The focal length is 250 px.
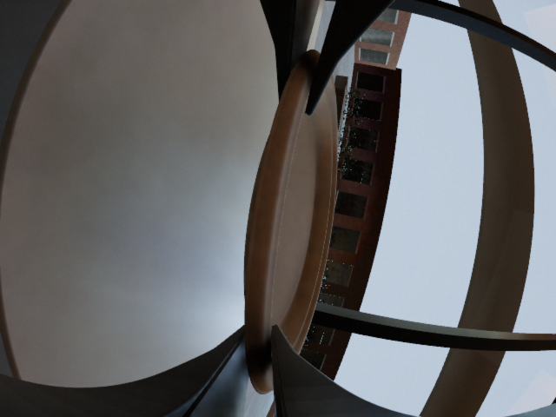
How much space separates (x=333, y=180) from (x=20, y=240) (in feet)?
0.96

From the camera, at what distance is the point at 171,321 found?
351mm

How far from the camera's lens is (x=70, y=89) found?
5.39 inches

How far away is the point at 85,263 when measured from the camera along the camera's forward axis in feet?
0.62

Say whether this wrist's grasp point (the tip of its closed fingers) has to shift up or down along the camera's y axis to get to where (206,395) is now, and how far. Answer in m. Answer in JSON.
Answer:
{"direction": "up", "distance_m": 0.018}

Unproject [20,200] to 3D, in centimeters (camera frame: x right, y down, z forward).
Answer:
(-18.8, -0.6, 11.6)

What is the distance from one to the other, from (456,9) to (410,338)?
4.945 ft

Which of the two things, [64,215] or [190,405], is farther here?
[64,215]

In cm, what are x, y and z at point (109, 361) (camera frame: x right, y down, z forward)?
(-20.4, 18.5, 21.8)

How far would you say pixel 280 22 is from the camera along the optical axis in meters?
0.07

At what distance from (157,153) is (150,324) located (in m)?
0.23

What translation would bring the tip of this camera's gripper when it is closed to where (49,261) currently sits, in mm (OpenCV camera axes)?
(-184, -9, 46)

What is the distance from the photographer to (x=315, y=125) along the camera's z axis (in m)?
0.21

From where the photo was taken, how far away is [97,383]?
0.20m

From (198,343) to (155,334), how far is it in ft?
0.56

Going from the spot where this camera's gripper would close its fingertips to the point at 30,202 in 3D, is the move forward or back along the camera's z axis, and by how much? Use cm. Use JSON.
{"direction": "forward", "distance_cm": 2.5}

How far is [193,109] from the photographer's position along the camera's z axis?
12.00 inches

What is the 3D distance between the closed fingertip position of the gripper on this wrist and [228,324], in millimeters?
578

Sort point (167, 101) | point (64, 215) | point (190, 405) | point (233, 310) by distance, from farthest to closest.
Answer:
point (233, 310)
point (167, 101)
point (64, 215)
point (190, 405)

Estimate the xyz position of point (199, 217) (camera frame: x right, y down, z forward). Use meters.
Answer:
(-0.124, 0.014, 0.386)

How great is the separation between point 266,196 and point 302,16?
0.238ft

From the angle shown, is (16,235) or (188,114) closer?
(16,235)

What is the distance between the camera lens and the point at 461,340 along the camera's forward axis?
70.7cm

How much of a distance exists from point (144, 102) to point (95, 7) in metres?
0.12

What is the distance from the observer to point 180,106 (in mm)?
278

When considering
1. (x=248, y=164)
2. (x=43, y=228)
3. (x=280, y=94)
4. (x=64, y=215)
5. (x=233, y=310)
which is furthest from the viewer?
(x=233, y=310)

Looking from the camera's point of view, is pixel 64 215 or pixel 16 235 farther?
pixel 64 215
